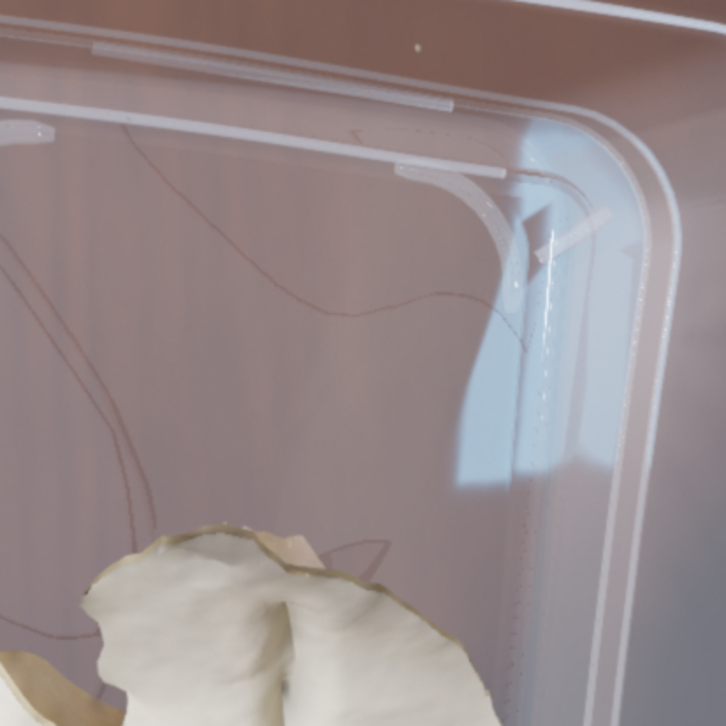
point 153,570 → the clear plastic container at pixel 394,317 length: 14.9 cm
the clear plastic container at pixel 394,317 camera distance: 19.5 cm
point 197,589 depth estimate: 4.8 cm
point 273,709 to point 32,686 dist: 1.7 cm
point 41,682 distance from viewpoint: 7.0 cm
